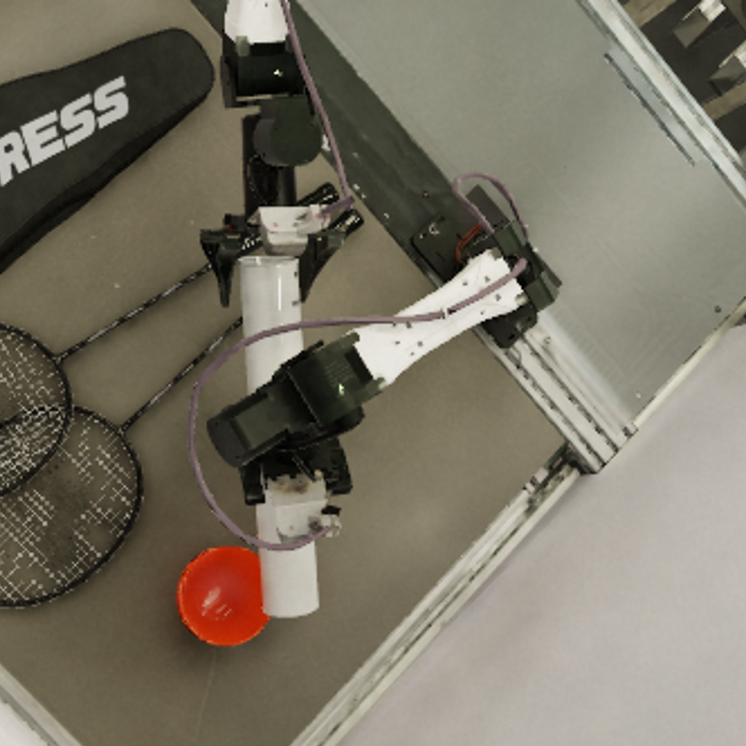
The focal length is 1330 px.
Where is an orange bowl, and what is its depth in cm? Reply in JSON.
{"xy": [210, 596], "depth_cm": 159.3}
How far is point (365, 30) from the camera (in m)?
1.772
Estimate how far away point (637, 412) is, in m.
1.866
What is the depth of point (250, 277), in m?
1.441
